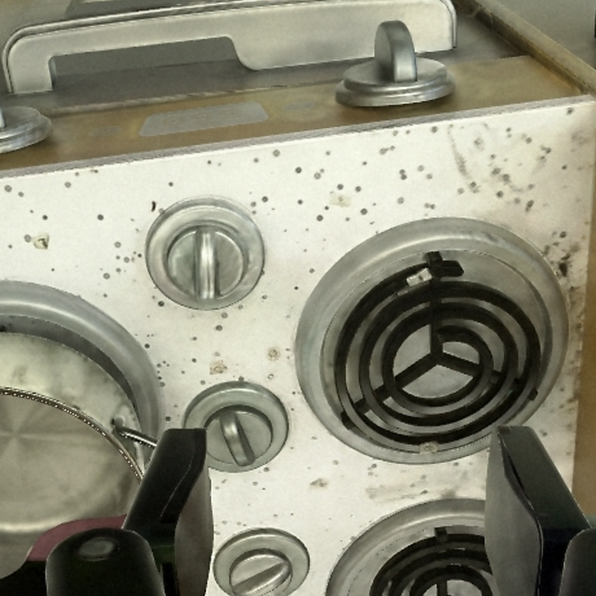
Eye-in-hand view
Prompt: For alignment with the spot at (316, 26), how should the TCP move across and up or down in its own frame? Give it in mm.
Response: To line the gripper up with the spot at (316, 26) in its own frame, it should move 8 millimeters to the left and 76 millimeters up.

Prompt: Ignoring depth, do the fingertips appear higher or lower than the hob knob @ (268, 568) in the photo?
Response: The fingertips are higher in the photo.

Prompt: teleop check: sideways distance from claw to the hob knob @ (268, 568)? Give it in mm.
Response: For the hob knob @ (268, 568): 34 millimeters to the left.

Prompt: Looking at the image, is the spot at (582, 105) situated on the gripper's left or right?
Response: Easy: right.

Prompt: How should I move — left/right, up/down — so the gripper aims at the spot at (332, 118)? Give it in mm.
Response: 0 millimeters to the left and 35 millimeters up to line up with the spot at (332, 118).

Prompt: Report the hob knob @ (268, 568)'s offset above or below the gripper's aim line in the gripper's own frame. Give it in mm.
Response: I'd say 203 millimeters down.

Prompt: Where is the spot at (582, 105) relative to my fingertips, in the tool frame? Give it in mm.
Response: The fingertips will meet the spot at (582, 105) after a gripper-frame move of 108 millimeters to the right, 42 millimeters up and 286 millimeters forward.

